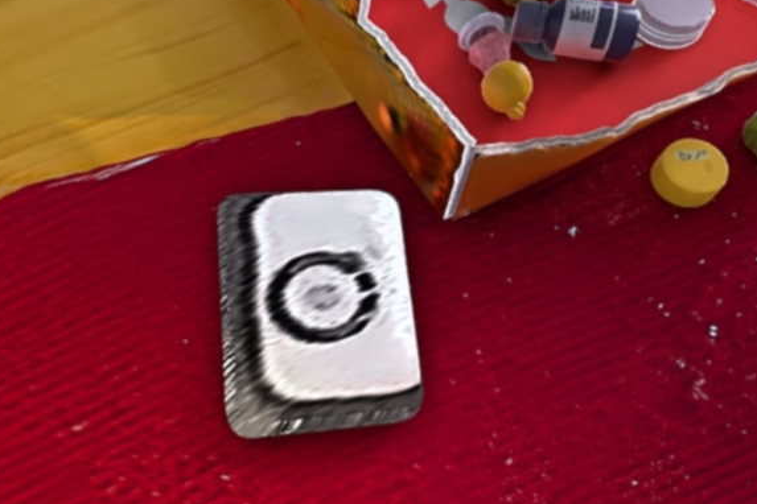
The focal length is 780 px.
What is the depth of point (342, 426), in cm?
32.7
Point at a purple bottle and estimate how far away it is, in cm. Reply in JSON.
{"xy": [600, 27], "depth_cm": 37.5}
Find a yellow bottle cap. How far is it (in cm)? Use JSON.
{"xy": [688, 168], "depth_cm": 36.5}
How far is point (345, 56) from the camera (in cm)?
38.9
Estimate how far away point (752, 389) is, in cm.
33.8
